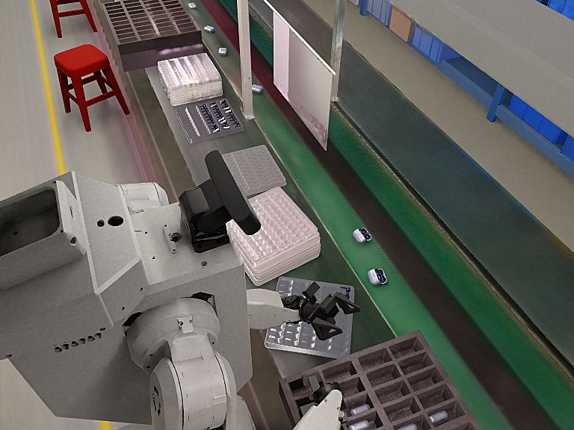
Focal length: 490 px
how far is it the spot at pixel (499, 331) to the stacked trays seen at (263, 266)
In m, please. Reply in plain English. Answer: I get 0.77 m.
Check whether the distance from the camera to the spot at pixel (381, 112) is below 6 m. Answer: Yep
Tell me the distance from the viewpoint to the stacked trays seen at (263, 266). In m, please. Reply in plain English. Answer: Close to 1.59 m.
depth from camera for the spot at pixel (463, 285)
In m, please. Reply in plain English. Answer: Estimated at 1.66 m.
Tell me the distance from the viewpoint to the spot at pixel (99, 429). In m, please. Reply in plain English. Answer: About 2.06 m from the camera.
